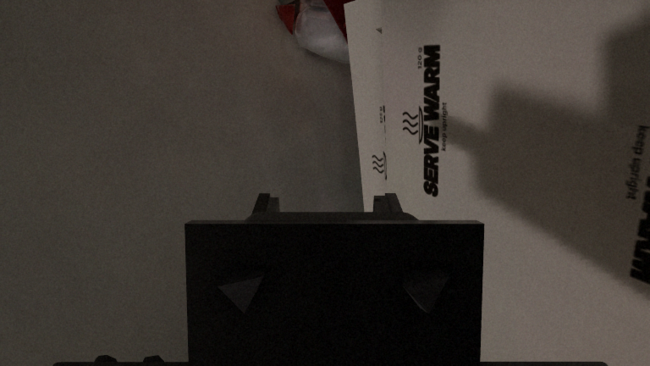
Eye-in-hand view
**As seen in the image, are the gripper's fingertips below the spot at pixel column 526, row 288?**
no

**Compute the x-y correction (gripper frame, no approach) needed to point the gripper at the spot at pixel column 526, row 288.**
8.3 centimeters right / 4.7 centimeters down

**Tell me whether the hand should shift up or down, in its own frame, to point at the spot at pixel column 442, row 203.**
down

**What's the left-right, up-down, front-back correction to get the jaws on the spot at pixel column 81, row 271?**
26.3 centimeters left / 22.7 centimeters down / 23.4 centimeters forward

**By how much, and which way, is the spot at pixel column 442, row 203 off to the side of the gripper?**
5.8 centimeters right

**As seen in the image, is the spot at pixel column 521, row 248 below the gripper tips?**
yes

